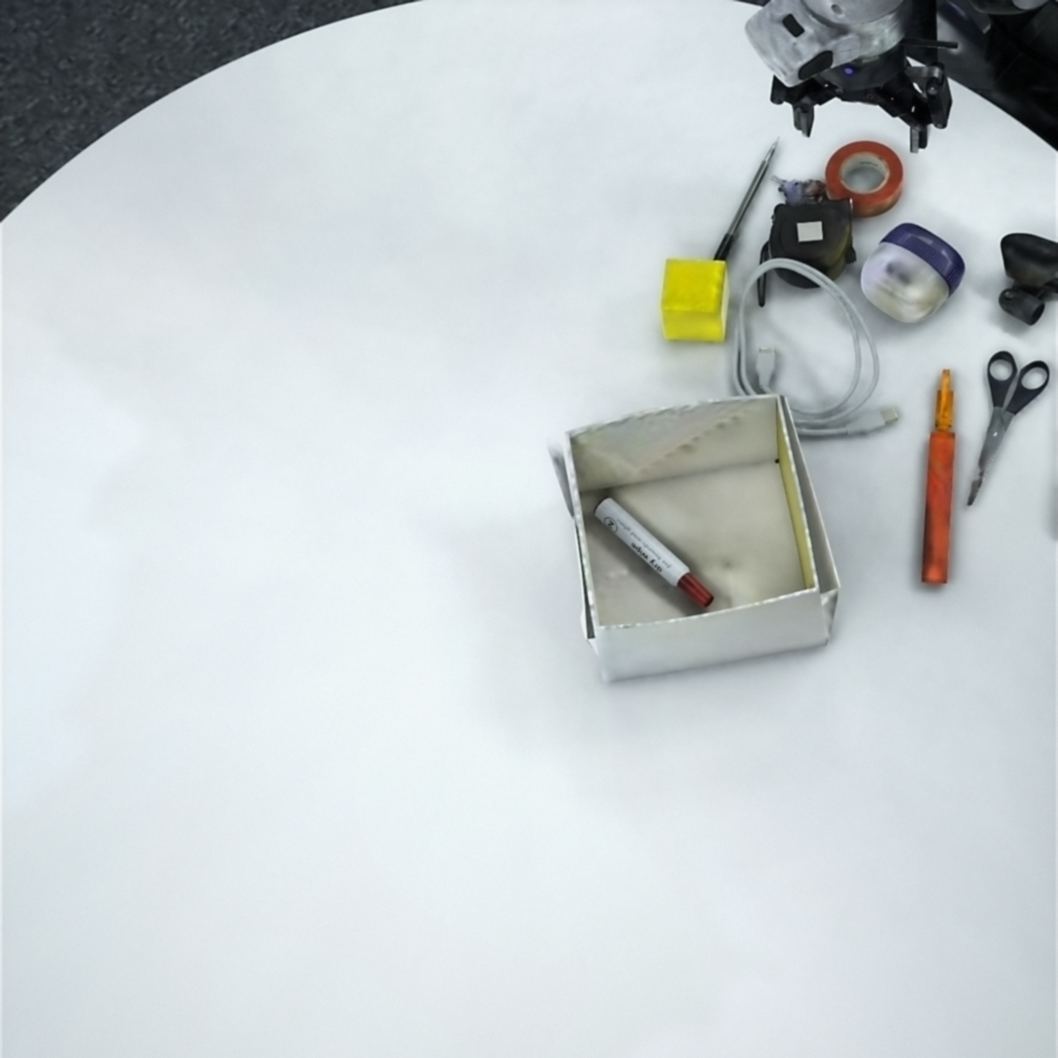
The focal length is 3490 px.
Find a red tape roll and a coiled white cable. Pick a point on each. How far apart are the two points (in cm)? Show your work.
Red tape roll: pixel (845, 158), depth ≈ 295.0 cm
Coiled white cable: pixel (797, 268), depth ≈ 287.0 cm
Offset in the image plane ≈ 10.9 cm
Depth offset = 295.0 - 287.0 = 8.0 cm
Total distance = sqrt(offset in the image plane^2 + depth offset^2) = sqrt(10.9^2 + 8.0^2) = 13.5 cm
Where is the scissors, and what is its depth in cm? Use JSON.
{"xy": [1018, 396], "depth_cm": 284.0}
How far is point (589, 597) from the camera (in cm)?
269.2
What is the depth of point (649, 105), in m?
3.022
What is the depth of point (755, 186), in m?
2.961
